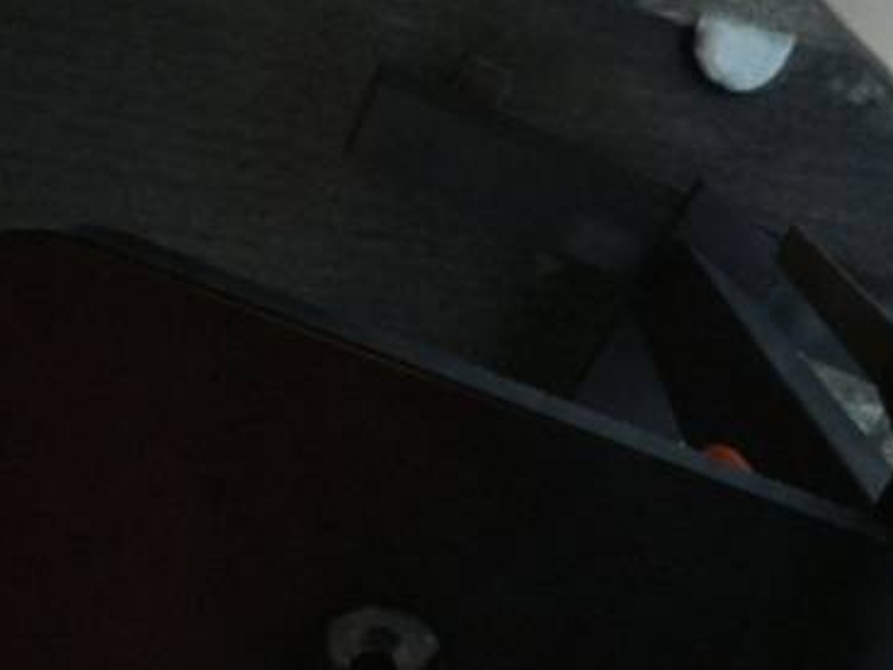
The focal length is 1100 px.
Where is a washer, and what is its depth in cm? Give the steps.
Position in the image: (331, 637)
Opposite edges: (303, 667), (443, 667)
Size in the image = 443 - 303 = 140 px
Real size: about 2.5 cm
Distance from the camera = focal length * real size / size in the image = 1100 * 2.5 / 140 = 19.6 cm
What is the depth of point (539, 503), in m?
0.192
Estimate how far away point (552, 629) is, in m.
0.199
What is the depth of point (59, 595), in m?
0.193
